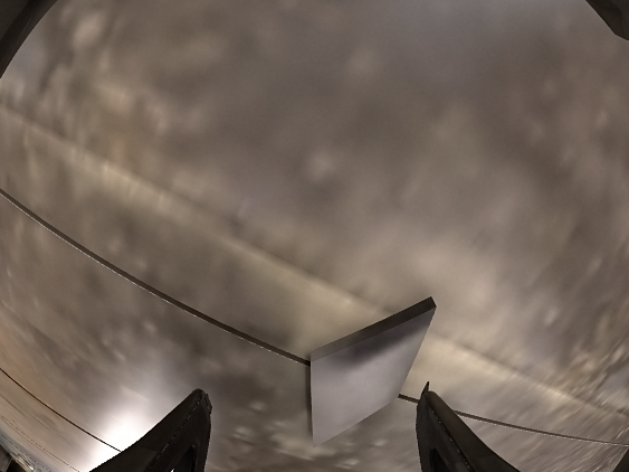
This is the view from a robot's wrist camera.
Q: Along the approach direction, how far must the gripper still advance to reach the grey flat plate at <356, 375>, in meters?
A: Looks like 0.008 m.
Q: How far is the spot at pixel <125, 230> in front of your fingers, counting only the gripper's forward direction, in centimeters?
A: Estimated 1.6 cm.
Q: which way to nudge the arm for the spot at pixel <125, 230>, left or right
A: From what I can see, left.
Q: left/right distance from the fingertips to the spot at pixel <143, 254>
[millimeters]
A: Approximately 55 mm to the left.
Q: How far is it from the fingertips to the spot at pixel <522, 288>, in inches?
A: 3.2 in, roughly.
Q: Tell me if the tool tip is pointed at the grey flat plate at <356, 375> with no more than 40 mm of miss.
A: Yep
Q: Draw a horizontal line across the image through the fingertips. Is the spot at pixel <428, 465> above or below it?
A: The spot at pixel <428, 465> appears below the fingertips in the image.
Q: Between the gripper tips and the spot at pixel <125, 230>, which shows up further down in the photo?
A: In the photo, the gripper tips appear further down.
